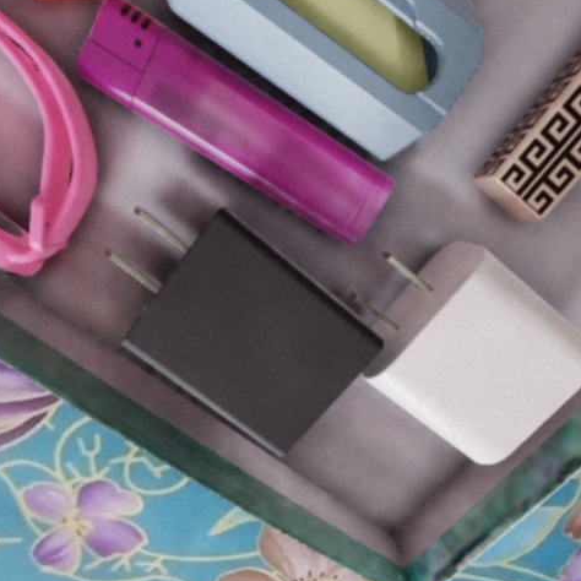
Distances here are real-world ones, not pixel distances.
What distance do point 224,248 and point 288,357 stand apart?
0.097 ft

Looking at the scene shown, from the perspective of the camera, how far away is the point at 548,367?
0.122m

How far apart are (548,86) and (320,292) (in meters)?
0.081

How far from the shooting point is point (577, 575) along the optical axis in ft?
0.560

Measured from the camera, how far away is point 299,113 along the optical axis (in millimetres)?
133

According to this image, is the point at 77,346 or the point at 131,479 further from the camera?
the point at 131,479

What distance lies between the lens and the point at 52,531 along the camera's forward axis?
0.154 meters

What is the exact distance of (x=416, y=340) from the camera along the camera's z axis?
0.117 m

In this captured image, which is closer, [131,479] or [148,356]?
[148,356]

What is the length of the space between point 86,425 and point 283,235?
0.088m

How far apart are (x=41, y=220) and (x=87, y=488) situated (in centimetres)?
9.5

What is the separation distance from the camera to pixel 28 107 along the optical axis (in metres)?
0.125

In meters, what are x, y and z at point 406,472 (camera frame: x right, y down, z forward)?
(0.038, 0.061, 0.155)

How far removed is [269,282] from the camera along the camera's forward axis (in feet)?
0.361

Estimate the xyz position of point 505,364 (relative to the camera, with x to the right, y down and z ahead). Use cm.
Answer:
(5.2, 1.9, 12.1)

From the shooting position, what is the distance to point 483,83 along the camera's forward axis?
13.6cm
